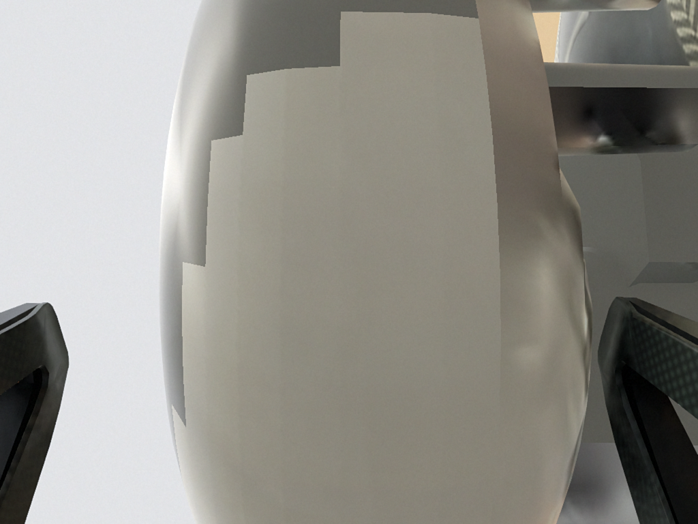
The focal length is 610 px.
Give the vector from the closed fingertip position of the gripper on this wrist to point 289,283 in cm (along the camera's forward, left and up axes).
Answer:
(-2.1, 0.6, 1.1)

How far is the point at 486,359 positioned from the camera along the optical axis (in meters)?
0.088

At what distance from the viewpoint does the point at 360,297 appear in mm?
87

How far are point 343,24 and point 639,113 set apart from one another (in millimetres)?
69

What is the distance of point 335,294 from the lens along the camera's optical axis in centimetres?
8.7

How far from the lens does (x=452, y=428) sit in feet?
0.289

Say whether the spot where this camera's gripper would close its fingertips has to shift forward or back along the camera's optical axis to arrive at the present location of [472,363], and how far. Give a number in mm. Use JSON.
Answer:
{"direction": "back", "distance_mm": 21}

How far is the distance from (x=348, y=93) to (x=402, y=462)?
5.6 cm

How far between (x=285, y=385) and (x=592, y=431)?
8.8cm

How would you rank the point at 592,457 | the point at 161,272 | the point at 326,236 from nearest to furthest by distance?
the point at 326,236 < the point at 161,272 < the point at 592,457

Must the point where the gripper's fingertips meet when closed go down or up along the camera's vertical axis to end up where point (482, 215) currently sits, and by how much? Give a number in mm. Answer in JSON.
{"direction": "up", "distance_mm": 21}

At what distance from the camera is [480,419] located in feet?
0.291

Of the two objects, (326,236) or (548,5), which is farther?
(548,5)

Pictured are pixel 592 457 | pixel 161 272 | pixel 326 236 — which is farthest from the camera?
pixel 592 457

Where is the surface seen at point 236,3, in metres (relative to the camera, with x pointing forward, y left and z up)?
(0.112, 0.021, 0.047)

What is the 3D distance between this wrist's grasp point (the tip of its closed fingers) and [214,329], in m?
0.024

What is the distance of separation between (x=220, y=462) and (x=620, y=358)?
6.7 cm

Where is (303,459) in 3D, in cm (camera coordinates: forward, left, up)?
(9.0, 0.7, -2.9)

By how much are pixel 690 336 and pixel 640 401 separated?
0.019 metres

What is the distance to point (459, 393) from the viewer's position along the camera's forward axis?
0.088 meters

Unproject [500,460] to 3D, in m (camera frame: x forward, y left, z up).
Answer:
(0.091, -0.023, -0.030)

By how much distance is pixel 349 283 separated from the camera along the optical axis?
0.087 meters

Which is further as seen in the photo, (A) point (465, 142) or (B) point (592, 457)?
(B) point (592, 457)

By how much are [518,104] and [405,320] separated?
4.0cm

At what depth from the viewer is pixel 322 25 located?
10.0 centimetres

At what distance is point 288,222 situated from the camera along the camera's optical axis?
3.50 inches

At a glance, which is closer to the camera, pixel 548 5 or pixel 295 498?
pixel 295 498
